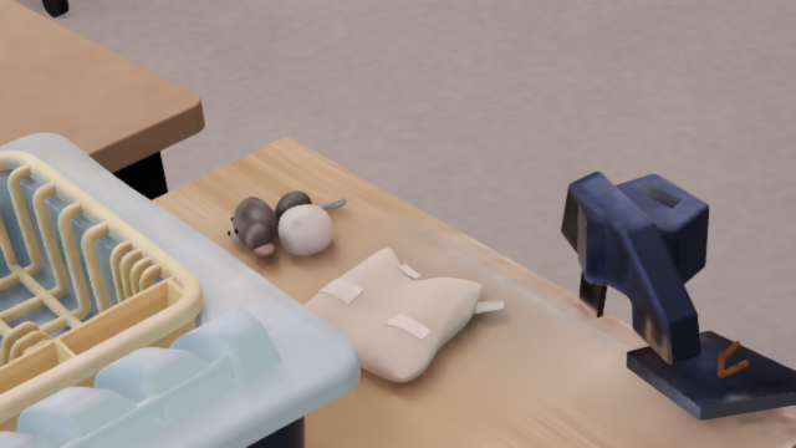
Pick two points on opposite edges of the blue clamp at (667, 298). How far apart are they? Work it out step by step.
Real span ≈ 12.7 cm
Opposite edges: (601, 173), (729, 415)
Span in pixels = √((729 - 601)² + (415 - 173)²) = 274 px
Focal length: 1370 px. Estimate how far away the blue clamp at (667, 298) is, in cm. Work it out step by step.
Distance from the camera = focal length · real span / span in pixels = 1370 · 12.7 / 274 = 63.5 cm
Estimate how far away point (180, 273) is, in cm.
57.5
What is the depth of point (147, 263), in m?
0.587
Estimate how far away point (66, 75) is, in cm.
102.5
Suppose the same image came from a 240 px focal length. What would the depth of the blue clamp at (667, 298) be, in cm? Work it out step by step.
Distance from the camera = focal length · real span / span in pixels = 240 · 12.7 / 274 = 11.1 cm
